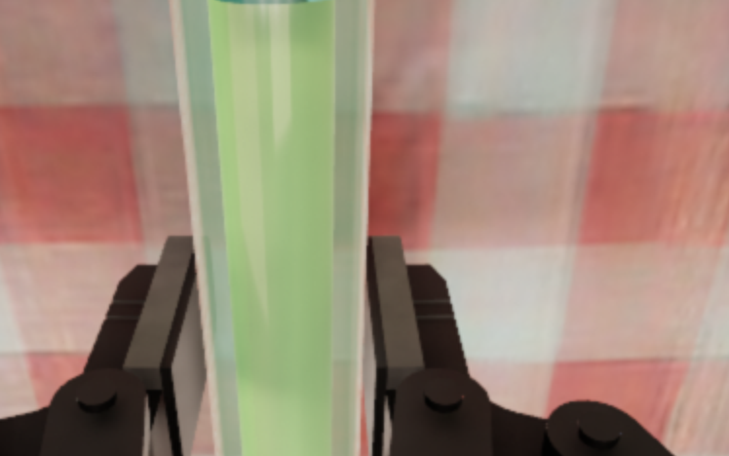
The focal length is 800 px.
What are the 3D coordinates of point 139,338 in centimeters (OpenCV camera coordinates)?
(-3.2, 1.6, 11.2)

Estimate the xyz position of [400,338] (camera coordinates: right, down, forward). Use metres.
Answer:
(0.005, 0.016, 0.114)

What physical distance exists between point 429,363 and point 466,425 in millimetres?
18

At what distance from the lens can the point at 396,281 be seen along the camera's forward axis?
0.413ft

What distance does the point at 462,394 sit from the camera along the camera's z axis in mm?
101

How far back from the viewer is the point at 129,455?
92mm

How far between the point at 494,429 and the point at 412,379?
0.49 inches

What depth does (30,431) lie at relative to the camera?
0.101 metres

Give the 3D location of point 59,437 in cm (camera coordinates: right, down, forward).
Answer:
(-3.7, 2.5, 9.4)

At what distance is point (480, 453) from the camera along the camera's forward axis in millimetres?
95

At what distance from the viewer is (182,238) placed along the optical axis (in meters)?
0.135

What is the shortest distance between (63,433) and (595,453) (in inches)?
2.50

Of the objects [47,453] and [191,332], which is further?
[191,332]

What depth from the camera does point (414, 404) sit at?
0.332 ft

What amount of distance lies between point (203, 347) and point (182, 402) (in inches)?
0.78

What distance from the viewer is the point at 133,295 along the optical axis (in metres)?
0.127

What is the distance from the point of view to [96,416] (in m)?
0.097

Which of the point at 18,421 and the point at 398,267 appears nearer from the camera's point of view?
the point at 18,421

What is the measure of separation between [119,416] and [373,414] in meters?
0.036

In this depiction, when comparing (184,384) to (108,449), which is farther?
(184,384)
